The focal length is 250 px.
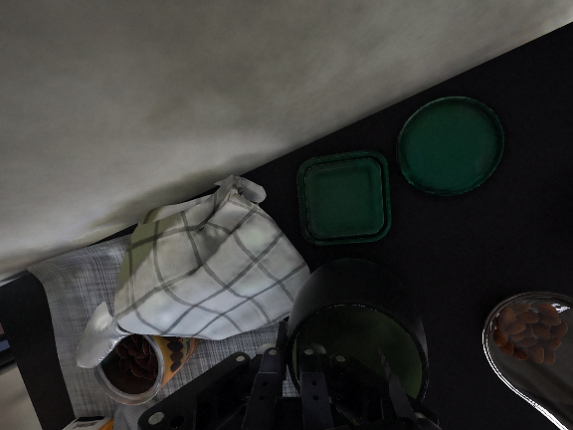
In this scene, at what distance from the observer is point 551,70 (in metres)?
0.203

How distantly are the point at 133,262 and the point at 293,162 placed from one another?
0.182 m

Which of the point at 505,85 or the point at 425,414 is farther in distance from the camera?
the point at 505,85

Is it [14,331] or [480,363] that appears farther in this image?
[14,331]

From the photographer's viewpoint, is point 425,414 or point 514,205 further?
point 514,205

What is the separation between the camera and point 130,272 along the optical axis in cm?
23.2

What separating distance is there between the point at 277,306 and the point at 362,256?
10.5 centimetres

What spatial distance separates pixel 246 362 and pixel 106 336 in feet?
0.600

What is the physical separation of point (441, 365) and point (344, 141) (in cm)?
24.7

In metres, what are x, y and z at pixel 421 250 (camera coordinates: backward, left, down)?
(-0.238, -0.136, 0.035)

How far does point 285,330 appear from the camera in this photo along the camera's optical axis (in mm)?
179

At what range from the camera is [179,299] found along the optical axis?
22.1 centimetres

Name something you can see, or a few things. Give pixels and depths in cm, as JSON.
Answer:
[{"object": "checked white towel", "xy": [199, 262], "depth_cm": 23.5}, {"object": "round green lid", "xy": [445, 142], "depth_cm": 22.4}]

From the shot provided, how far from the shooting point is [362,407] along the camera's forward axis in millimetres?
125

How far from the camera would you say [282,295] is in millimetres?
257

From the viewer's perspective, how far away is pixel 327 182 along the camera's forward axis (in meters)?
0.252

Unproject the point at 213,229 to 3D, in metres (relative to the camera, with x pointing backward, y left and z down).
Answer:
(-0.245, 0.070, 0.014)

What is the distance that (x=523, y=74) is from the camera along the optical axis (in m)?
0.208
